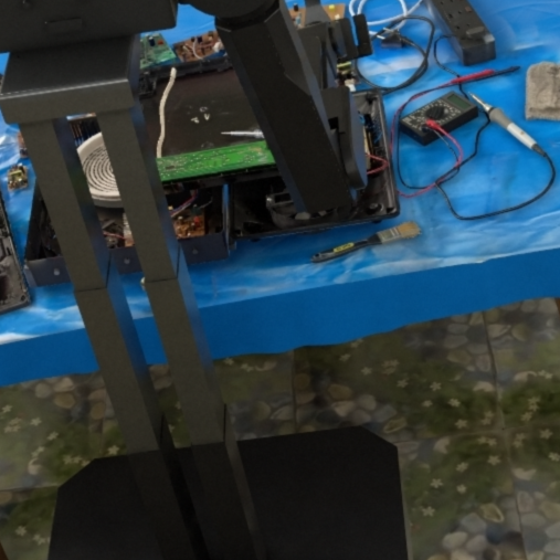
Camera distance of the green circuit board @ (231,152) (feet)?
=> 7.6 feet
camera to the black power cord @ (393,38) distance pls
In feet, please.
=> 8.7 feet
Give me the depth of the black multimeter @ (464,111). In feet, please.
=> 7.9 feet
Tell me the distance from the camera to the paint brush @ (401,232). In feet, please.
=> 7.3 feet
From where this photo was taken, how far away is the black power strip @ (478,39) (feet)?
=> 8.4 feet
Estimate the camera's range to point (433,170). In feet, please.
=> 7.7 feet
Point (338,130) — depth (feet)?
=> 6.4 feet
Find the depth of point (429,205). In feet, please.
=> 7.5 feet
